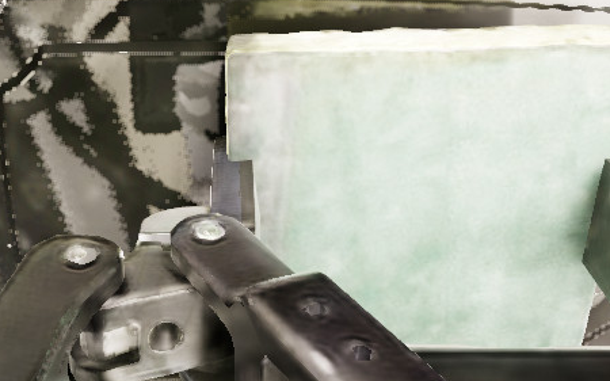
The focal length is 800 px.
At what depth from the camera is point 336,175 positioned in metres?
0.150

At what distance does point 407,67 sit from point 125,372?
7.0 centimetres

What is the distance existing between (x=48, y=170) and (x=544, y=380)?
0.114 m

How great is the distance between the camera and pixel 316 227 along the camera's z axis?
154mm

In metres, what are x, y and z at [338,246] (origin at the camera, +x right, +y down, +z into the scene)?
(0.006, 0.011, 0.156)

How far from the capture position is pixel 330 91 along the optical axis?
14.3cm

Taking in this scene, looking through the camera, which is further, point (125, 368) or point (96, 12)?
point (96, 12)

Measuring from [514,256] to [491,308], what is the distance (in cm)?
1.2

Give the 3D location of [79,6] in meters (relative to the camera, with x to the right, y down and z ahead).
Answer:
(-0.044, -0.036, 0.156)

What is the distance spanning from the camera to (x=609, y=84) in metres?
0.145

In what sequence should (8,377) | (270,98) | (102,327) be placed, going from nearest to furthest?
(8,377)
(102,327)
(270,98)

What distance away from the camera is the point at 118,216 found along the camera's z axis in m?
0.174

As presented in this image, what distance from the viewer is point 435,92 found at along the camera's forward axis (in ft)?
0.472

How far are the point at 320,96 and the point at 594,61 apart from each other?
4.7cm

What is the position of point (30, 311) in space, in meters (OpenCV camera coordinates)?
(-0.035, 0.015, 0.098)

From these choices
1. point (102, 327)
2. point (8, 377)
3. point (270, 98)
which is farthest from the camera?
point (270, 98)

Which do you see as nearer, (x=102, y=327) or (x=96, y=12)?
(x=102, y=327)

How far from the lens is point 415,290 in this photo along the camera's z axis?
16.2cm

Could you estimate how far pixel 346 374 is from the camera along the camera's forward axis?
0.083 metres

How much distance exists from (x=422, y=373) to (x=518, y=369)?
18mm

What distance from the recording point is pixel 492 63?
0.466ft

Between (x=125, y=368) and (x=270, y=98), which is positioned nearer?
(x=125, y=368)
